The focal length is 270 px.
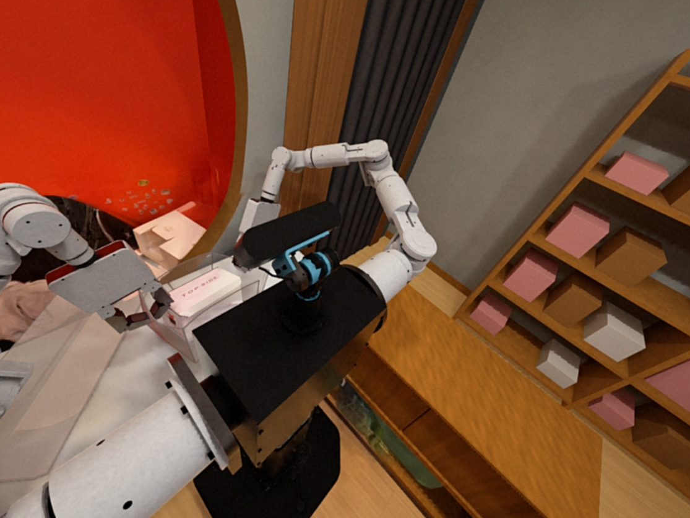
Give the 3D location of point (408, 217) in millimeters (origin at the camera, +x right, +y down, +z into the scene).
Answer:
(188, -124, 780)

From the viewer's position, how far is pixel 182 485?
0.358 m

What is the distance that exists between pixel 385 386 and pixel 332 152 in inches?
36.33

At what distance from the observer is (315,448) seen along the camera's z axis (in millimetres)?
1202

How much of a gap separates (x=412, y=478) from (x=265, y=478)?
71.8cm

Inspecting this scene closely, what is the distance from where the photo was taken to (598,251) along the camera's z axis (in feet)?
5.204

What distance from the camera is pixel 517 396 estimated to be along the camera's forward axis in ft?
3.290

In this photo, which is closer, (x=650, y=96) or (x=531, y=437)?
(x=531, y=437)

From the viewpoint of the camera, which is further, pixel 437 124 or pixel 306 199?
pixel 437 124

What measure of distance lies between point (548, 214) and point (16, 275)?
2627 millimetres

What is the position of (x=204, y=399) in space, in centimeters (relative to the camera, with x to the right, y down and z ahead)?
(-18.1, 18.1, 36.1)

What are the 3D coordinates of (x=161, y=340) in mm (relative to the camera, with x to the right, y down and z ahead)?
(-616, 272, 937)

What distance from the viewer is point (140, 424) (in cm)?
35.5

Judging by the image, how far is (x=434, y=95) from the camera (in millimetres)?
1749

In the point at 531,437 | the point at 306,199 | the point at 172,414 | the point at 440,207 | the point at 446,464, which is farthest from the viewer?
the point at 440,207

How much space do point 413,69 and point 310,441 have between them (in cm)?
194.3

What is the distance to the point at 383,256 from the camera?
684mm

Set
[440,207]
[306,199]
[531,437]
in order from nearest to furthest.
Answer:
[531,437] → [306,199] → [440,207]

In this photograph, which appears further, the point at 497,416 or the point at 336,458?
the point at 336,458

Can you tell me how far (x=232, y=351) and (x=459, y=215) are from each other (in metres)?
2.184

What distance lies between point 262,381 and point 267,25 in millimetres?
1006

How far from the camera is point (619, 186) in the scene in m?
1.227

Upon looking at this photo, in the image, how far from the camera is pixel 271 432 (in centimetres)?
42.9
